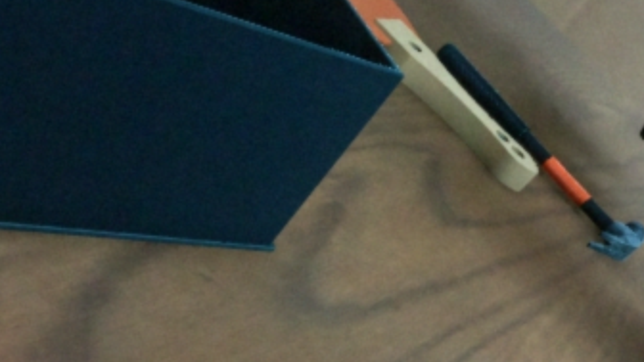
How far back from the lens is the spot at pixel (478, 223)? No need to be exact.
17 inches
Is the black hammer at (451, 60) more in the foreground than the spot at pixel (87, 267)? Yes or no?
no
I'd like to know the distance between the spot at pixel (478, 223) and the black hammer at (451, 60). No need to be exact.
7 inches
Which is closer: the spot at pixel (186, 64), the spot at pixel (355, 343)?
the spot at pixel (186, 64)
